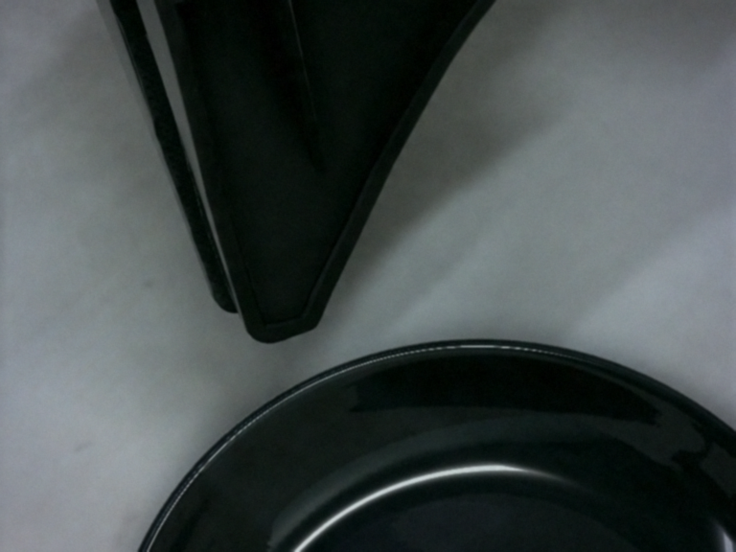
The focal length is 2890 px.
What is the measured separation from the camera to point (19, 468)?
615 millimetres

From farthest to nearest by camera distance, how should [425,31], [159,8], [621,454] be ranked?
1. [621,454]
2. [425,31]
3. [159,8]

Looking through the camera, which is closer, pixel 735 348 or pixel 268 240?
pixel 268 240

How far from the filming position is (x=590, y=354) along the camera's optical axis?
0.607 meters

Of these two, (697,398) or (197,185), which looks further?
(697,398)

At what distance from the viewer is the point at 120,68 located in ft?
2.158

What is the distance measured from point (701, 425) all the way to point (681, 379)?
0.090 ft

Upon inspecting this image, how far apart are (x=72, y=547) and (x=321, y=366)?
2.64 inches

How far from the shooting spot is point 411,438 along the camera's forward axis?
0.611m

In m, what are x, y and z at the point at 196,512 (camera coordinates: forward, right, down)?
(0.593, -0.035, 0.049)

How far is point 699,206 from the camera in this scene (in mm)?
645

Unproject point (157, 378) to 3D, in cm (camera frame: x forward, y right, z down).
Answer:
(62.5, -4.6, 2.2)

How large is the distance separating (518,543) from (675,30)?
0.134 meters

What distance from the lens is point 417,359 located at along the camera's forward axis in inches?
23.86

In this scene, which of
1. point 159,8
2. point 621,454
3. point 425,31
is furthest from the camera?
point 621,454

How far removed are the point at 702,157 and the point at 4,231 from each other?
0.157 m

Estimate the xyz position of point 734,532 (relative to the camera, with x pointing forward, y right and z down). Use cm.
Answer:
(60.0, 7.6, 5.3)

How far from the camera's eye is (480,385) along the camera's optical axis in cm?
61.0

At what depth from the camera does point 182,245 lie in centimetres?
63.9

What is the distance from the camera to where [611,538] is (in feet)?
1.985

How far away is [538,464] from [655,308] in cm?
4.9

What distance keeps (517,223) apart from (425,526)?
77 millimetres

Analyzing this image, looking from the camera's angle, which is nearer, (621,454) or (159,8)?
(159,8)
